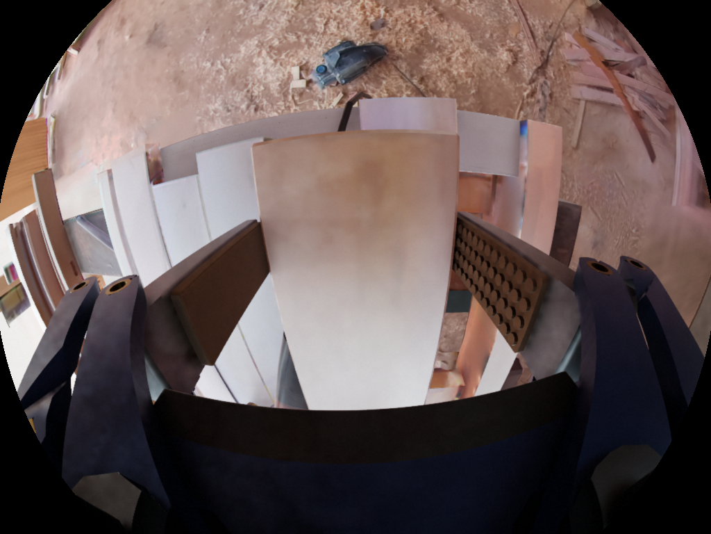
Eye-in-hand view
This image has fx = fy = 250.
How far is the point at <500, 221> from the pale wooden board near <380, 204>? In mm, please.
roughly 226 mm
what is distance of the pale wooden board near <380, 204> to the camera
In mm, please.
roughly 78 mm
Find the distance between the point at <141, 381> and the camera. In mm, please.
roughly 17 mm
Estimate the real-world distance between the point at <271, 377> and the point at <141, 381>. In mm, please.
roughly 324 mm
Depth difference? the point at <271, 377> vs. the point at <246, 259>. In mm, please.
roughly 225 mm
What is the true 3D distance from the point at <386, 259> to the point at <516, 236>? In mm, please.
roughly 194 mm
